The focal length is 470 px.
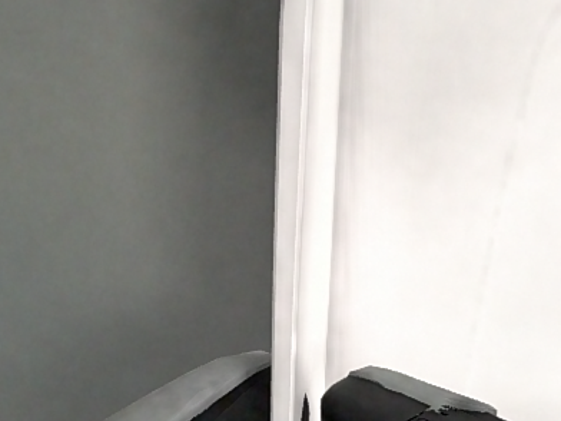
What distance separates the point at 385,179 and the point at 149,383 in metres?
0.118

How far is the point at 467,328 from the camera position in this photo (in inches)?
6.57

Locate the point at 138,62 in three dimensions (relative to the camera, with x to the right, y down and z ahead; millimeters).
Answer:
(-44, -44, 146)

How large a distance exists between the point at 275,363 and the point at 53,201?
122 millimetres

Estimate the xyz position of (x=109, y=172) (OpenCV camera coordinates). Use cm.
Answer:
(-5.7, -1.1, 15.6)

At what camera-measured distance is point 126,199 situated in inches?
6.23

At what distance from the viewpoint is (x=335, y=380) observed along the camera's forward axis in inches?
6.86

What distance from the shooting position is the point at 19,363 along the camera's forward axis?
0.583 feet

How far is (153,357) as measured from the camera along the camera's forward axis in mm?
176

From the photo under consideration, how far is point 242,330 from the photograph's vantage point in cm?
17.2

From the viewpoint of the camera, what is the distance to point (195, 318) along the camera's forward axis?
17.1cm

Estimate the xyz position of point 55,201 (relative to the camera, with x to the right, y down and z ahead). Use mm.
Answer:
(-77, -2, 159)

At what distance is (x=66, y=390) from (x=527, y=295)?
0.176m

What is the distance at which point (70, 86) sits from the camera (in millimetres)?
148

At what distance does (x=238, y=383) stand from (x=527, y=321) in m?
0.126

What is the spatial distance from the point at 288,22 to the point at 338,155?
0.097 metres

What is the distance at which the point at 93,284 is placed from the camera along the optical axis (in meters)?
0.168
